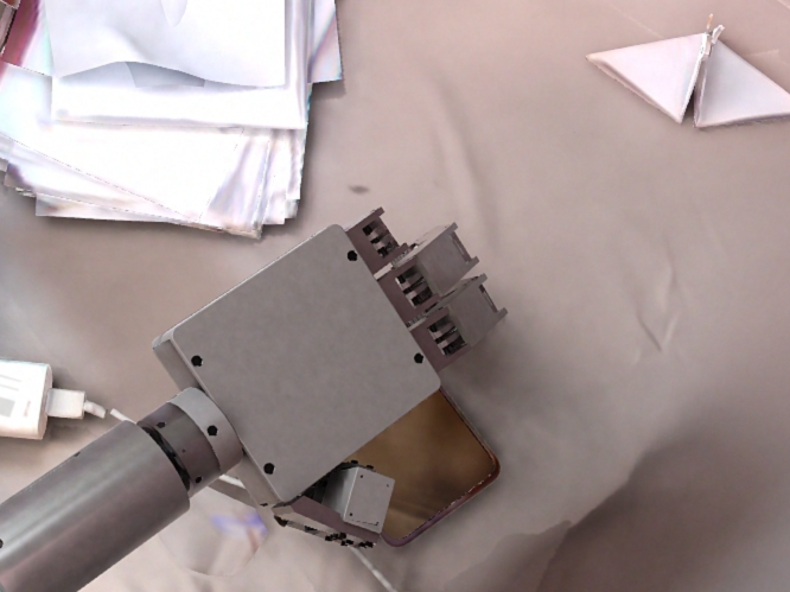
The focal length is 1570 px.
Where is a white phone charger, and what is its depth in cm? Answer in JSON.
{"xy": [1, 395], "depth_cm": 85.6}
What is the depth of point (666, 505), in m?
0.90
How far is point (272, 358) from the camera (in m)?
0.72
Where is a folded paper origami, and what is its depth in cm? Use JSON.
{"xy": [732, 78], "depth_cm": 98.2}
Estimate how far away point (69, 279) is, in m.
0.90
